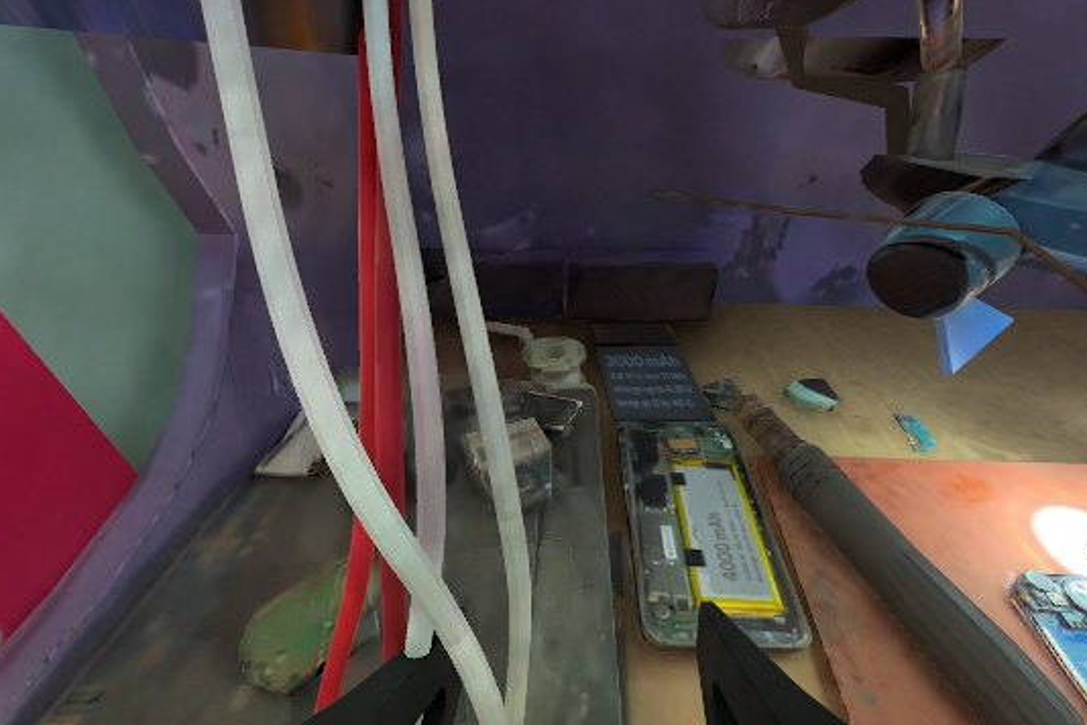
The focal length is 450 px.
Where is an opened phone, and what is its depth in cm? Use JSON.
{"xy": [701, 530], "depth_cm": 24.8}
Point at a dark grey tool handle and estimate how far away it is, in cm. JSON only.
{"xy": [809, 481], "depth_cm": 25.2}
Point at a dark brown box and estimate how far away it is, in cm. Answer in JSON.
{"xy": [625, 277], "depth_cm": 42.9}
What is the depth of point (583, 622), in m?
0.193
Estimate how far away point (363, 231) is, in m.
0.093
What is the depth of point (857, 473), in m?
0.291
